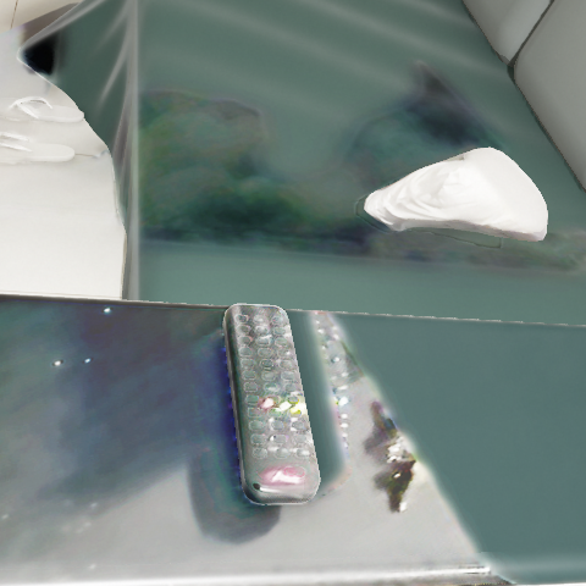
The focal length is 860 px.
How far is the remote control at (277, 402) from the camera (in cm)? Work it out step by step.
Physical span ≈ 4.6 cm
Edge pixels: (233, 408), (305, 399)
Span in the image = √((305 - 233)² + (408 - 399)²) = 73 px
Depth = focal length × physical span / span in the image = 860 × 4.6 / 73 = 54.2 cm
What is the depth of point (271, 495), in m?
0.50
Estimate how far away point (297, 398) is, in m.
0.55
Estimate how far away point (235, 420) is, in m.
0.54
